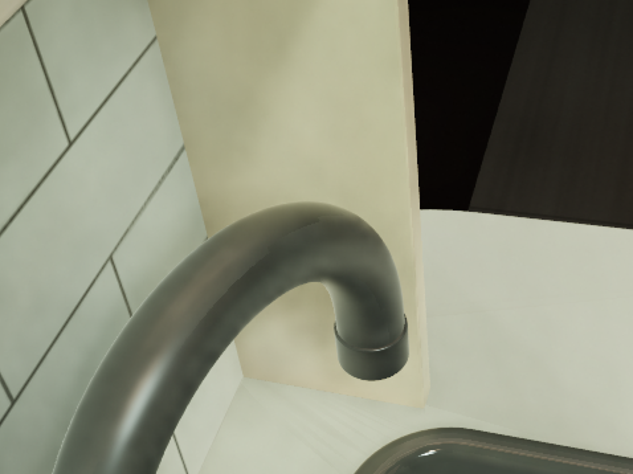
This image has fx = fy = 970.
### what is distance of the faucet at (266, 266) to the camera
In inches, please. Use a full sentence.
From the lens, the faucet at (266, 266) is about 8.0 in away.

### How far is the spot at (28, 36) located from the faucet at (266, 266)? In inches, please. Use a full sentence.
distance from the spot at (28, 36) to the faucet at (266, 266) is roughly 2.8 in

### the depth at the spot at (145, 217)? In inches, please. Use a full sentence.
The spot at (145, 217) appears at a camera distance of 10.6 in.

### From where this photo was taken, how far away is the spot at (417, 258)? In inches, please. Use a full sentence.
Along the camera's viewing axis, the spot at (417, 258) is 11.6 in out.

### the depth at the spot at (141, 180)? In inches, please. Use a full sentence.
Along the camera's viewing axis, the spot at (141, 180) is 10.4 in out.

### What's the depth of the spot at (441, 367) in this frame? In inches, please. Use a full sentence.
The camera sees the spot at (441, 367) at a depth of 13.8 in.

